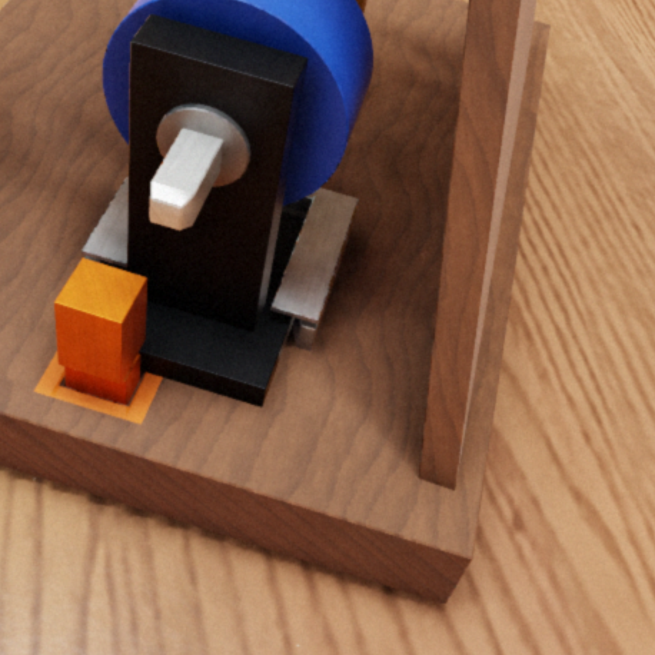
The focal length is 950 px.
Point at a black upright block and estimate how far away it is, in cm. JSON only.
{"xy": [223, 47], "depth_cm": 16.8}
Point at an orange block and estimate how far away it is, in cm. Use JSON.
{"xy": [105, 325], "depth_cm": 18.2}
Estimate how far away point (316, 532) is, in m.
0.20
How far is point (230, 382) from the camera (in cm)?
20.3
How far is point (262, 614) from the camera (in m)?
0.20
